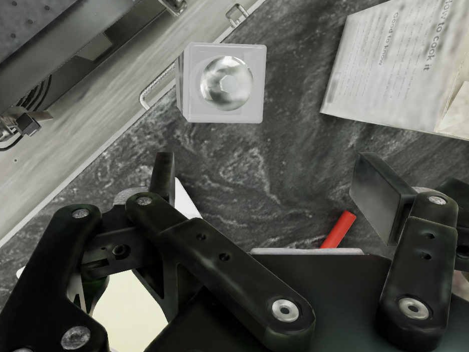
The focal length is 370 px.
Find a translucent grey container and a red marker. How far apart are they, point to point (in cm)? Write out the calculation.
Translucent grey container: pixel (240, 82), depth ≈ 21.0 cm
Red marker: pixel (340, 229), depth ≈ 39.1 cm
Offset in the image plane ≈ 17.3 cm
Depth offset = 39.1 − 21.0 = 18.1 cm
Distance = √(offset in the image plane² + depth offset²) = √(17.3² + 18.1²) = 25.0 cm
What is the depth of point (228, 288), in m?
0.078
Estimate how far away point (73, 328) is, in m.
0.074
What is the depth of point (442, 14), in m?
0.234
